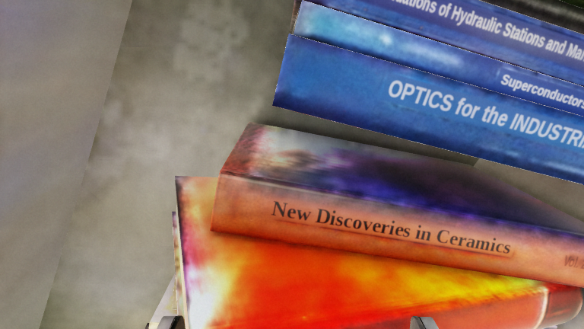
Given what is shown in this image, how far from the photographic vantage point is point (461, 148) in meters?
0.12

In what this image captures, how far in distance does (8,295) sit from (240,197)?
296mm

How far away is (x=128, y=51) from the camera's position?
0.29 metres

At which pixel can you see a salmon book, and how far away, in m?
(403, 208), 0.163 m

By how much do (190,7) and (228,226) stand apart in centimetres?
21.4

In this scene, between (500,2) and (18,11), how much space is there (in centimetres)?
23.5

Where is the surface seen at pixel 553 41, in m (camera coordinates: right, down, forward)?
(0.101, -0.048, 0.120)

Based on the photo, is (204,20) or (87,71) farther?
(204,20)

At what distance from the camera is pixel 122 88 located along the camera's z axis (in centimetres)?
29.9

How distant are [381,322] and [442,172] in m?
0.17

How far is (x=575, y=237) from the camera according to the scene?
172mm

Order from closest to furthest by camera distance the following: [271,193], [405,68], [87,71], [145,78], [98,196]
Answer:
[405,68]
[271,193]
[87,71]
[145,78]
[98,196]

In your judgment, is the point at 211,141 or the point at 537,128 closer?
the point at 537,128

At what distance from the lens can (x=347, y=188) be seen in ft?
0.56

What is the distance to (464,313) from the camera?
0.15 m

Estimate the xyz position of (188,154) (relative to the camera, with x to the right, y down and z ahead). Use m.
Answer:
(-0.108, -0.011, 0.324)

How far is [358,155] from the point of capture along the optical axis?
255mm

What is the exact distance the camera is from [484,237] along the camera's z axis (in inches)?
6.55
